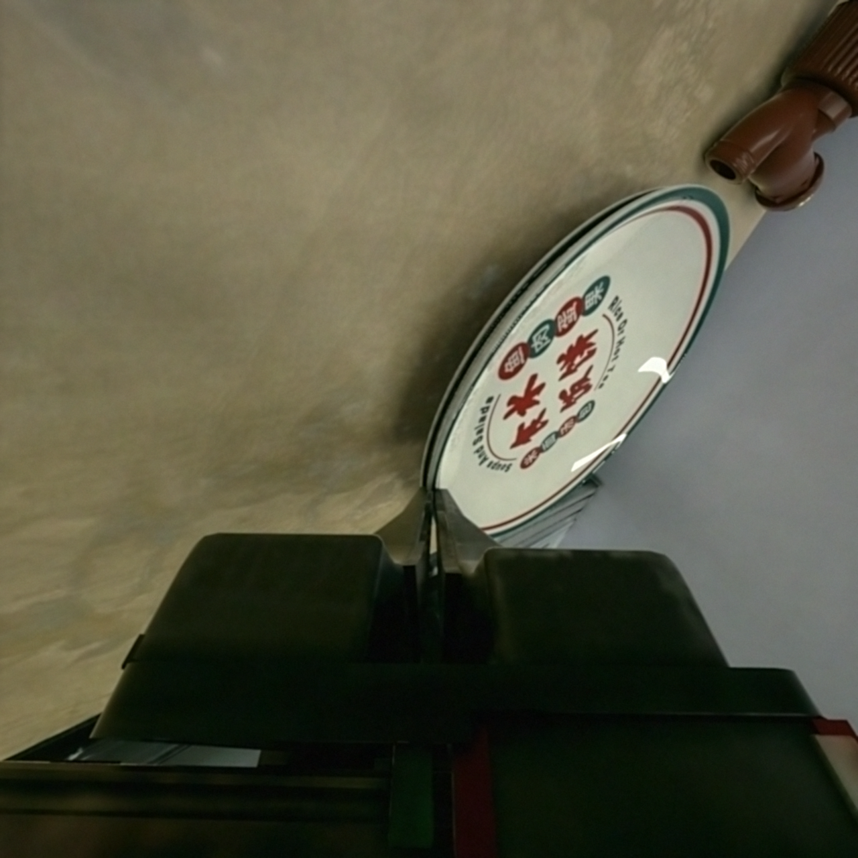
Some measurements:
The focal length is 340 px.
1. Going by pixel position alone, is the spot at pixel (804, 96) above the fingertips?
Yes.
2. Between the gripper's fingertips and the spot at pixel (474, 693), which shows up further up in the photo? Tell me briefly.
The gripper's fingertips are further up in the photo.
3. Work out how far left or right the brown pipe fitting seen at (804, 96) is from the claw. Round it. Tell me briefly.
Should be 15 centimeters right.
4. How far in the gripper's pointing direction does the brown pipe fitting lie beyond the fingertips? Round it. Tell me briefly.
Roughly 11 centimeters ahead of the tips.
